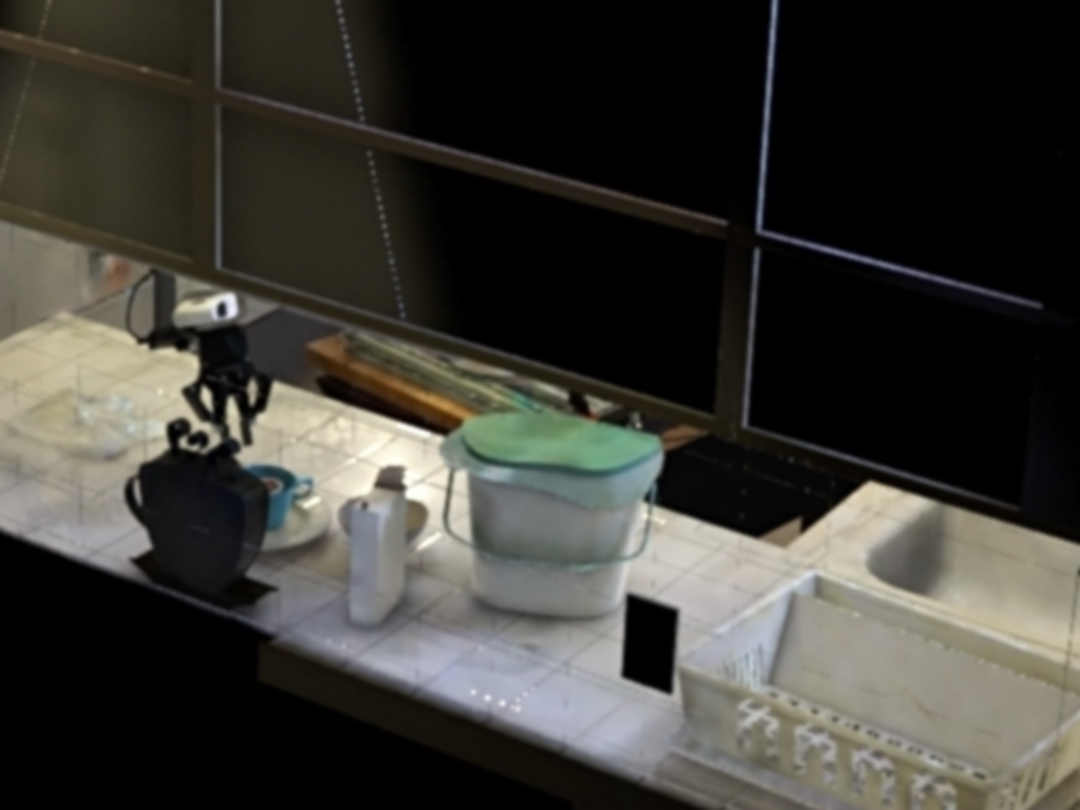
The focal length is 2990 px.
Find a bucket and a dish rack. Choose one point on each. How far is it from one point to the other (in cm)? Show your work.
Bucket: pixel (601, 482), depth ≈ 385.9 cm
Dish rack: pixel (869, 638), depth ≈ 372.7 cm
Gap across the image ≈ 38.3 cm
Depth gap = 385.9 - 372.7 = 13.2 cm
Total distance = √(gap across the image² + depth gap²) = √(38.3² + 13.2²) = 40.5 cm
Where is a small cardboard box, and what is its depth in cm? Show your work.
Pixel: (376, 544)
Edges: (374, 627), (381, 469)
Size in pixels = √((381 - 374)² + (627 - 469)²) = 158 px
Actual size ≈ 20.8 cm
Depth = focal length × actual size / size in pixels = 2990 × 20.8 / 158 = 393.6 cm
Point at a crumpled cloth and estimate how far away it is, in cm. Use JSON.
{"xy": [95, 443], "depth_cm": 433.6}
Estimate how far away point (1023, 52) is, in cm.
305.2
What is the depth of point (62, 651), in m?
4.160
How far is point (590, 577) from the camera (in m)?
3.936
